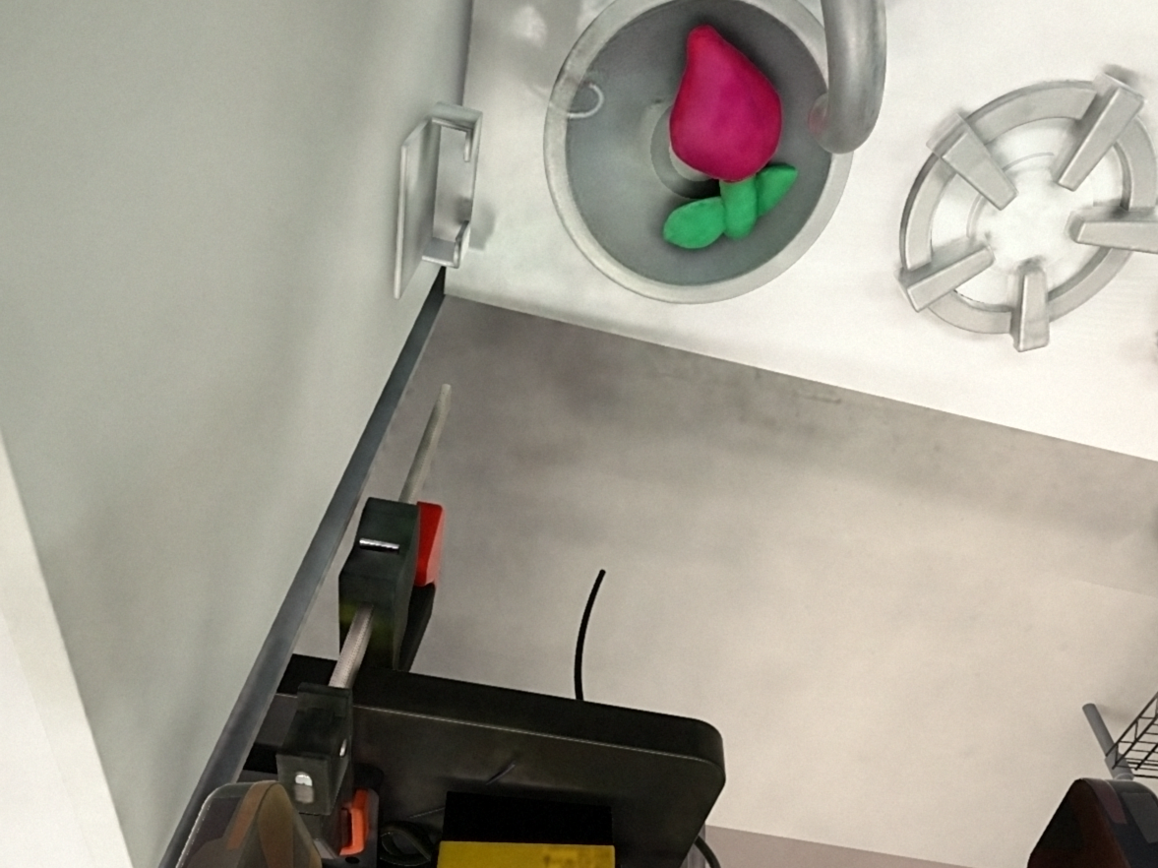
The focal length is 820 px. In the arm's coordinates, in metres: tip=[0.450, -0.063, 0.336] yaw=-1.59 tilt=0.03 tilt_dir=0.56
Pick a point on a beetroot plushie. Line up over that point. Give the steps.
Beetroot plushie: at (725, 125)
Where the gripper would land: (653, 62)
Gap right in the image ≈ 0.036 m
Gap up in the image ≈ -0.019 m
Image right, in the arm's axes = (cos(yaw), sin(yaw)) = (cos(-1.59), sin(-1.59)) = (-0.019, -1.000)
Image up, in the arm's axes = (-sin(yaw), cos(yaw)) = (1.000, -0.019)
Move = gap right × image right + gap up × image up = 0.036 × (-0.019, -1.000) + (-0.019) × (1.000, -0.019) = (-0.020, -0.036) m
Goal = tip + move = (0.450, -0.063) + (-0.020, -0.036) = (0.430, -0.099) m
Length of the move = √((-0.020)² + (-0.036)²) = 0.041 m
Lined up before the move (within 0.02 m)? 0.041 ≥ 0.02, so no
